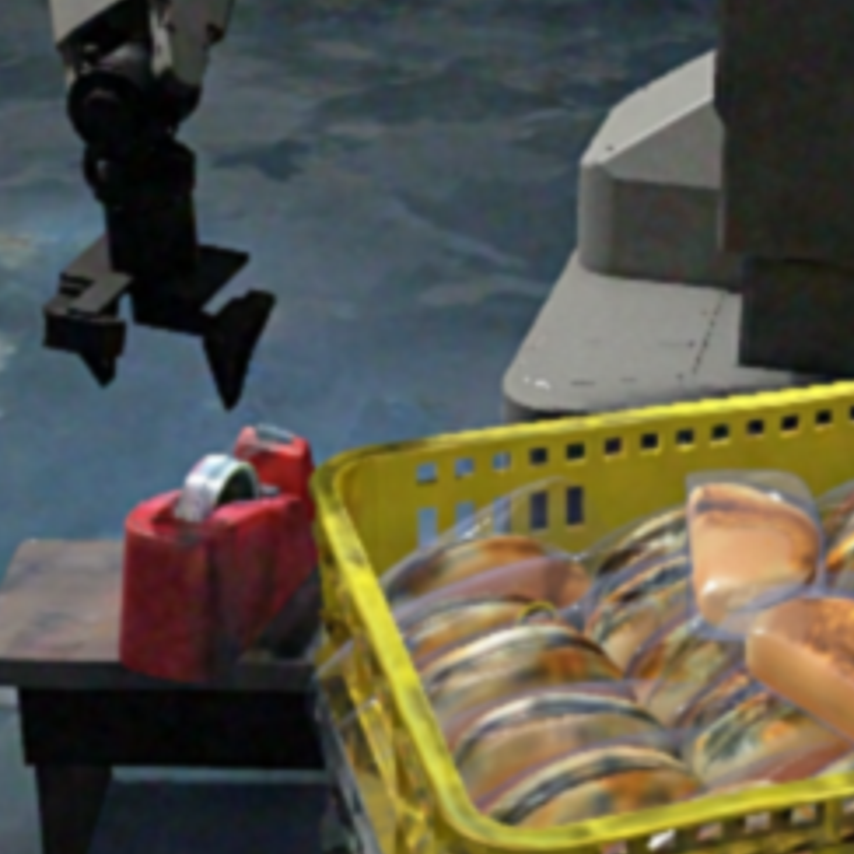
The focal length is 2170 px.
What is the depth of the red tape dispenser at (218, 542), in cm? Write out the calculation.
Physical size ≈ 15.5 cm
Endpoints: (218, 452), (218, 675)
Apparent size = 675 - 452 = 223 px
Distance from the camera = focal length · physical size / apparent size = 2170 · 15.5 / 223 = 150.8 cm
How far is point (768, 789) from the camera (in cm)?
108.5
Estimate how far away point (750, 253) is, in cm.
182.7
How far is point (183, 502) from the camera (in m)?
1.50
